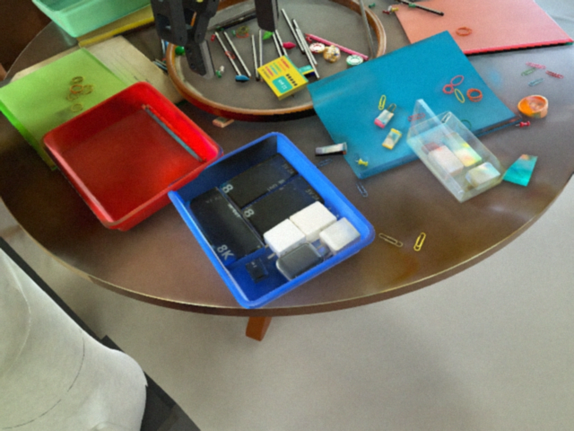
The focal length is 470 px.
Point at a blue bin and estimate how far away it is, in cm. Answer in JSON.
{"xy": [208, 178], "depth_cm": 73.8}
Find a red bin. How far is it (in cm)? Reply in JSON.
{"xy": [138, 148], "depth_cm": 81.7}
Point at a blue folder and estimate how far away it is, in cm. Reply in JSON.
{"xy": [402, 78], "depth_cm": 84.9}
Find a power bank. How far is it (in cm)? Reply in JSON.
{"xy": [230, 233], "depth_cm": 68.1}
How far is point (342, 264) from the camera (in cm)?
65.9
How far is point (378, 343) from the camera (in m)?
1.334
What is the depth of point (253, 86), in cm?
88.8
